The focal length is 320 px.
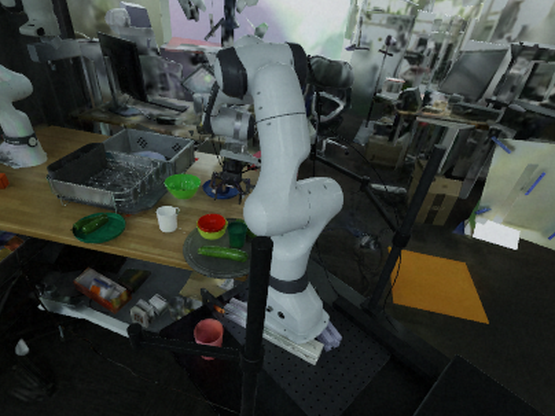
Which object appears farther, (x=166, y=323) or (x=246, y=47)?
(x=166, y=323)

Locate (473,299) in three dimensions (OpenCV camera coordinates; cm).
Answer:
(135.8, 64.4, 216.3)

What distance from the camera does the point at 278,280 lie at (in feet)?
2.653

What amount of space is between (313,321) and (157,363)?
44.64 inches

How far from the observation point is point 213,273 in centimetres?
109.3

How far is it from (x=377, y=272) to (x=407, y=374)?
1.508 metres

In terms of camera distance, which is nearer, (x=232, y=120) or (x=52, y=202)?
(x=232, y=120)

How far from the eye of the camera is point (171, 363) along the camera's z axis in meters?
1.573

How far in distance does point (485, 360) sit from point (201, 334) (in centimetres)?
176.4

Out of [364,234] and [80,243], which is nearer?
[80,243]

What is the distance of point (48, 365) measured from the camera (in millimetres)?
1503

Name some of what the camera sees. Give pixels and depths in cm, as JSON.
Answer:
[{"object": "gray plastic bin", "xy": [139, 140], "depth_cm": 180.4}, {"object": "dark green plate", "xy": [109, 232], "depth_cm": 123.4}]

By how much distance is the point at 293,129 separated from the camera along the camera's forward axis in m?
0.678

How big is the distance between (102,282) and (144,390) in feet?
2.068

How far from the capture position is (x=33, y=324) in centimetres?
168.7

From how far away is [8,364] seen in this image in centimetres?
149.1

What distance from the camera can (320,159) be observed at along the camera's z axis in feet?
3.960

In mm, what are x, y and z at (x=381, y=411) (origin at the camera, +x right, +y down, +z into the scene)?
(261, 510, 753)
